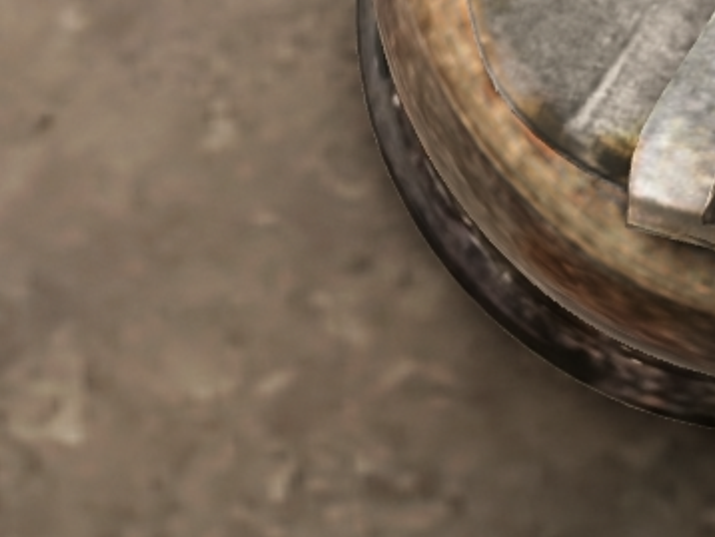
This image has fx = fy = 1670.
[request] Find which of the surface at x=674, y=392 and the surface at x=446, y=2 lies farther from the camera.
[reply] the surface at x=674, y=392
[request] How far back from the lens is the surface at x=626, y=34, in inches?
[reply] 10.0 inches
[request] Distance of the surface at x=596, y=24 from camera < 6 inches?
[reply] nope
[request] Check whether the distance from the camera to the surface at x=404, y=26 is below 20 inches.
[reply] yep
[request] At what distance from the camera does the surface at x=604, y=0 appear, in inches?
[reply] 10.0 inches
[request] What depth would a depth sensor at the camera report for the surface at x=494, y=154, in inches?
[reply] 10.2 inches
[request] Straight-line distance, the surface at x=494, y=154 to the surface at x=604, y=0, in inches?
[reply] 1.1 inches
